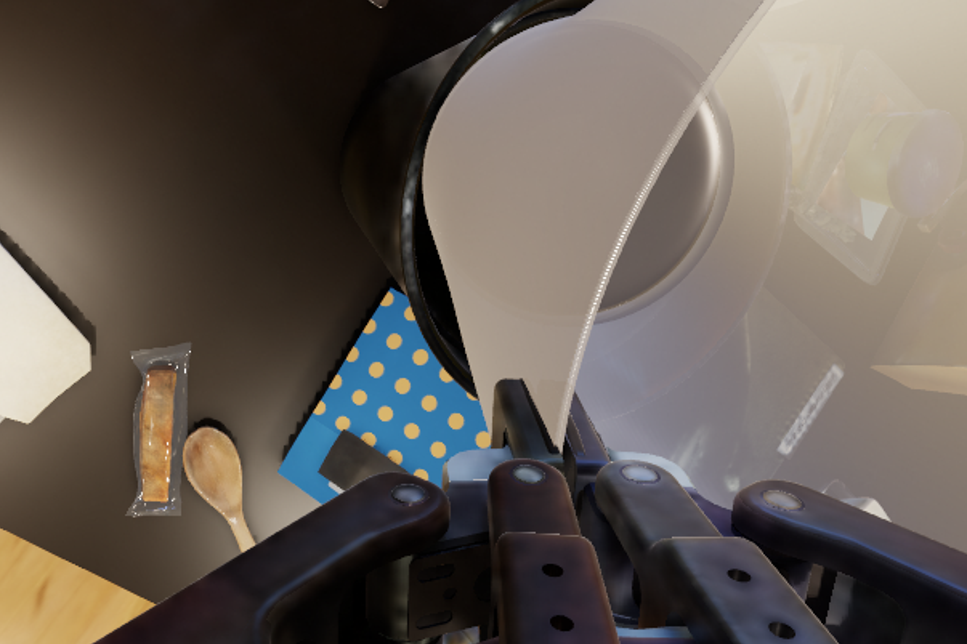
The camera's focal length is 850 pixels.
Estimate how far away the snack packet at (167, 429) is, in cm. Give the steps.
True size ≈ 4.5 cm
Edges: (133, 429), (187, 430)
Size in the image = √((187 − 133)² + (430 − 429)²) = 54 px
Depth = focal length × true size ÷ size in the image = 850 × 4.5 ÷ 54 = 70.8 cm
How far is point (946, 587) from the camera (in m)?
0.10
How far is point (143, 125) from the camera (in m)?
0.66
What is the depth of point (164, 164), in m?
0.68
